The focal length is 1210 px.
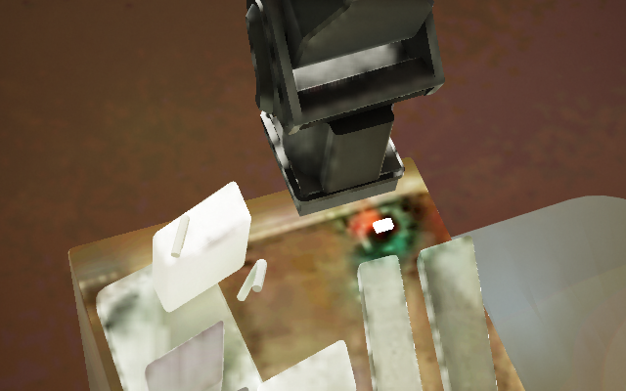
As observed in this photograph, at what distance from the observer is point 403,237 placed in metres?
0.909

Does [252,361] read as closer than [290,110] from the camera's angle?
No

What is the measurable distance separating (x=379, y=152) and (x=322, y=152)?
30mm

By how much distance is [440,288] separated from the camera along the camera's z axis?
87.0cm

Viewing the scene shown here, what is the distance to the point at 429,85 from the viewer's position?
613 millimetres

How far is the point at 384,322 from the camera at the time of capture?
85.6 cm

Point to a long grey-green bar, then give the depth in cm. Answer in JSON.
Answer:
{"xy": [457, 310], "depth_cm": 86.2}

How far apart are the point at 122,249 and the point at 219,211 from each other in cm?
11.5

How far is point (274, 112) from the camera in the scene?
613 mm

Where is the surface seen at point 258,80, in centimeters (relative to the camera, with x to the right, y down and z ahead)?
(-2.7, -5.7, 60.4)

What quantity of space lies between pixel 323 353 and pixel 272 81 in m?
0.232

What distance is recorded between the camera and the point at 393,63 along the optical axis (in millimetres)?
634

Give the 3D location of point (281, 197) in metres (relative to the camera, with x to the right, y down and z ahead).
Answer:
(-0.024, 0.002, 0.916)

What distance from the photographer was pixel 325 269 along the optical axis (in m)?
0.888

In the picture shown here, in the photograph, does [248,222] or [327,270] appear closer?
[248,222]

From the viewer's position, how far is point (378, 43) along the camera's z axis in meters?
0.602

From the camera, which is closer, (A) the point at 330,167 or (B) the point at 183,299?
(A) the point at 330,167

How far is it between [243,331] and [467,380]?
0.160 m
